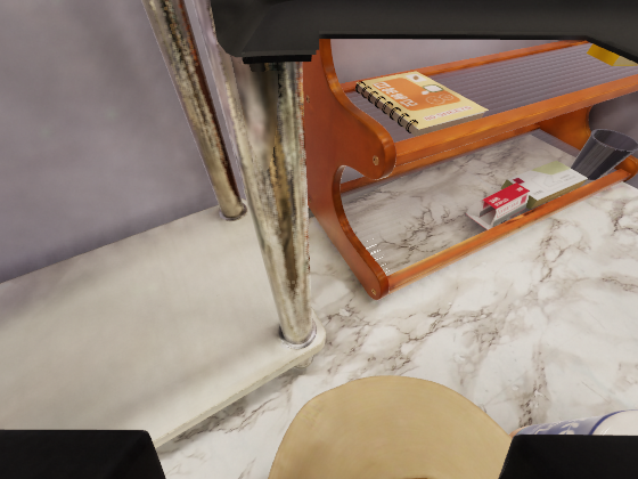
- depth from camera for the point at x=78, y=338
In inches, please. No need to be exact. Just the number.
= 9
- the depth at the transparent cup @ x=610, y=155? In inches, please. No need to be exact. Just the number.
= 16
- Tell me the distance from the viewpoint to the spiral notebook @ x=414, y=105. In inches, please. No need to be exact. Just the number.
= 10
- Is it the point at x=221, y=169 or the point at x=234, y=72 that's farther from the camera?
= point at x=221, y=169
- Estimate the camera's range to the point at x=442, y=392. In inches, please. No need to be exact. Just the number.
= 5
